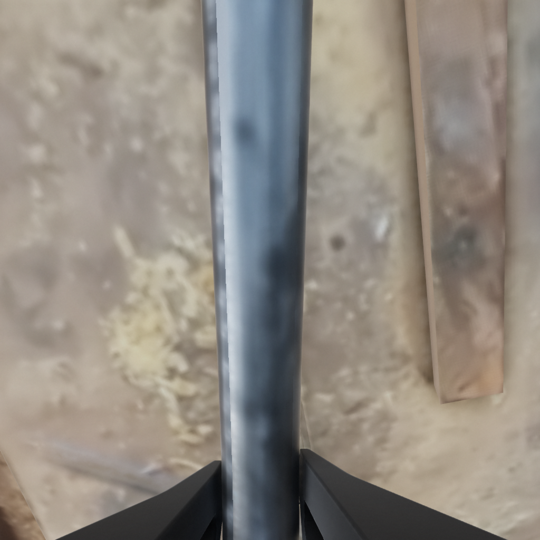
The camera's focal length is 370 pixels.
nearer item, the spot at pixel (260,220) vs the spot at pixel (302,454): The spot at pixel (260,220)
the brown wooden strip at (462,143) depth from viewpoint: 110 mm
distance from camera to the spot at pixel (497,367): 134 mm
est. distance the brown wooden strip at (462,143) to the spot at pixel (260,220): 79 mm
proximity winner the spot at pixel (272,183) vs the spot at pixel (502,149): The spot at pixel (272,183)
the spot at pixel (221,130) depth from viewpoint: 63 mm
